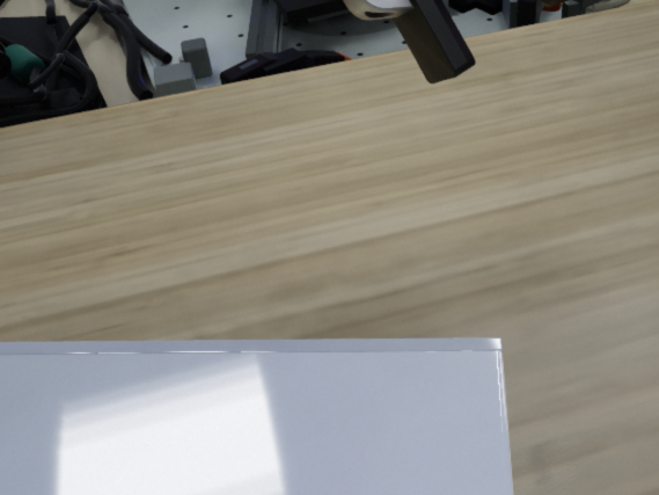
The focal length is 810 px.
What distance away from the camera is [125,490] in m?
0.124

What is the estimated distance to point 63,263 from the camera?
403mm

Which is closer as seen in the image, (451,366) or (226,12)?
(451,366)

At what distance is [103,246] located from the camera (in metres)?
0.409

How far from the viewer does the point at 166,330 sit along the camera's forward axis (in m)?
0.365

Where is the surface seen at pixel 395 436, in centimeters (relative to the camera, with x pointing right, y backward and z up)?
(1.0, -12.5, -2.8)

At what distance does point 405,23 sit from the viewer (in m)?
0.232

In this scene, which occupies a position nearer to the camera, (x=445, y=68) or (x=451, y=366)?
(x=451, y=366)

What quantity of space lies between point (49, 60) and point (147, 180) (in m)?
0.338

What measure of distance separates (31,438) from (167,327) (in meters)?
0.235

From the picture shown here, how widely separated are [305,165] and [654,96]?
0.206 meters

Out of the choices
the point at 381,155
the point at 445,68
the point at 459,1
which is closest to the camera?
the point at 445,68

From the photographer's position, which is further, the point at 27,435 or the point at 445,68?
the point at 445,68

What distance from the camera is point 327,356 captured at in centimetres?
13.7

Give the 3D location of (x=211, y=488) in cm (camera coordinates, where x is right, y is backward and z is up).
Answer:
(-1.7, -12.3, -3.4)

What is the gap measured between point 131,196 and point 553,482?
257mm

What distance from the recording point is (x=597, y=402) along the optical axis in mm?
312

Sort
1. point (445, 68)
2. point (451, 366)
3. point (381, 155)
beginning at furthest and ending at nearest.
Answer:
1. point (381, 155)
2. point (445, 68)
3. point (451, 366)

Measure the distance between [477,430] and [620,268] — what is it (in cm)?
26.0

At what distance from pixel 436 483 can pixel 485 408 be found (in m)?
0.015

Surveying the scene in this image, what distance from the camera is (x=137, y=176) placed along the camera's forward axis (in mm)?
446

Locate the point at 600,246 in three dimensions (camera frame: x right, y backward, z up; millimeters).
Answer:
(126, -370, 0)

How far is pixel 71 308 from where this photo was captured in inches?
15.00
